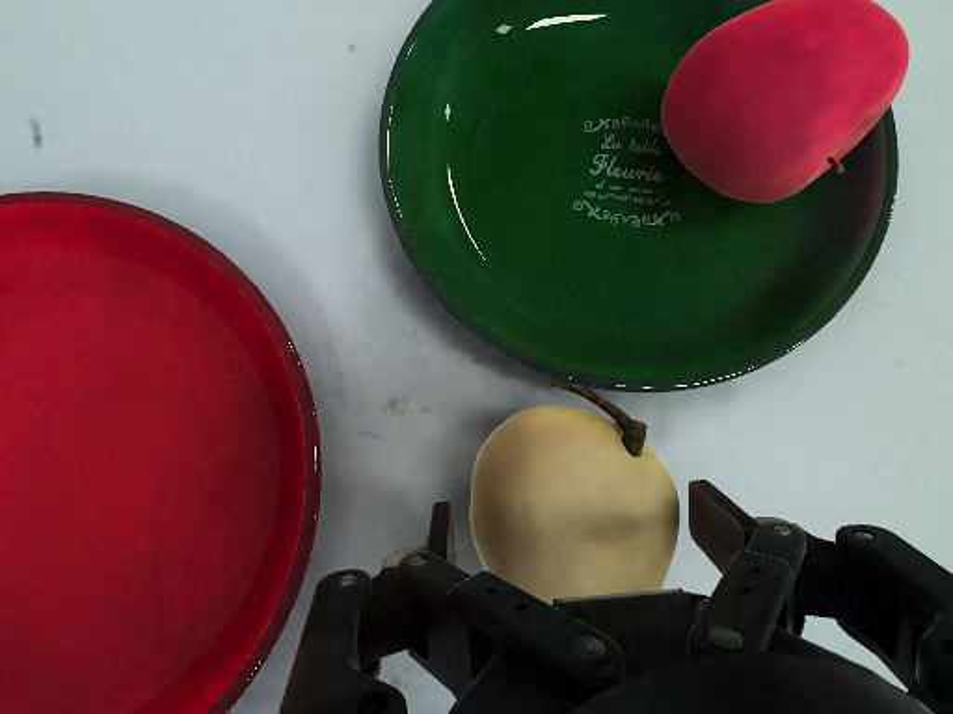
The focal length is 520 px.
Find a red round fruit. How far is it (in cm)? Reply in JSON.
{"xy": [749, 132], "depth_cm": 19.2}
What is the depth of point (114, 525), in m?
0.230
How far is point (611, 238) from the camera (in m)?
0.250
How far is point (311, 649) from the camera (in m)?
0.109
